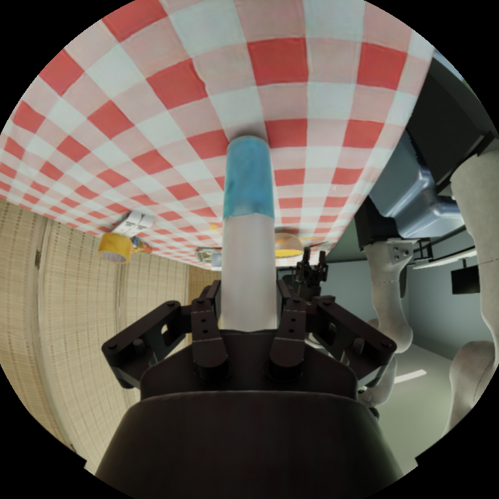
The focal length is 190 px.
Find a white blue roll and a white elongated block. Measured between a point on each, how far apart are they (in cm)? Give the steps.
White blue roll: at (254, 225), depth ≈ 13.8 cm
White elongated block: at (131, 229), depth ≈ 37.2 cm
Offset across the image ≈ 27.4 cm
Depth offset = 37.2 − 13.8 = 23.4 cm
Distance = √(offset across the image² + depth offset²) = √(27.4² + 23.4²) = 36.0 cm
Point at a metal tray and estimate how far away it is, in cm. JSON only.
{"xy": [204, 258], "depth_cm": 82.8}
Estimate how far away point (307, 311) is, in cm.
10.8
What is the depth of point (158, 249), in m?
0.637
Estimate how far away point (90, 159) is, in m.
0.162
